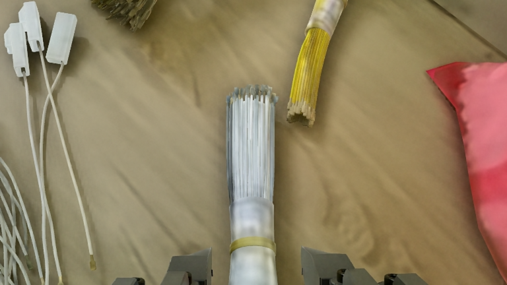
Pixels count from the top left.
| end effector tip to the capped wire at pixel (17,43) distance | 15.5cm. |
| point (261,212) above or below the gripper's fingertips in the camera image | Above. |
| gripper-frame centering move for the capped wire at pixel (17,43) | Left 11.3cm, up 8.6cm. |
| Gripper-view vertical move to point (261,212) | Up. |
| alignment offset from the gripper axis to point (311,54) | Right 3.3cm, up 8.1cm. |
